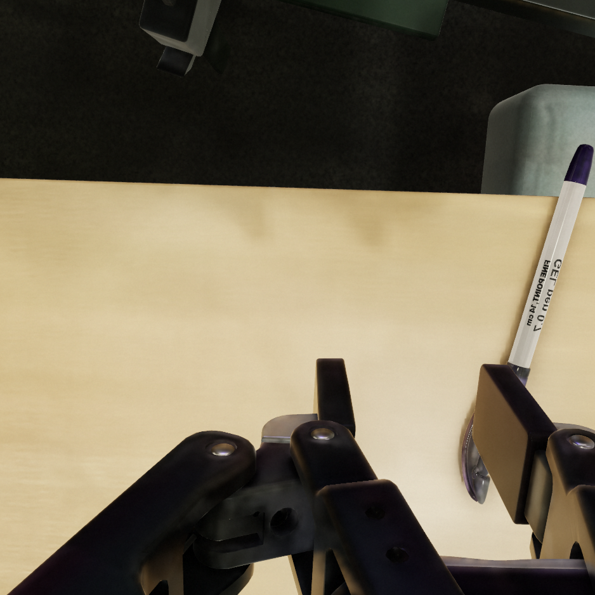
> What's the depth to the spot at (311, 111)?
968 millimeters
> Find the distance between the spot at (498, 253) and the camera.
255 millimeters
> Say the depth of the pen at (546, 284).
248 millimeters
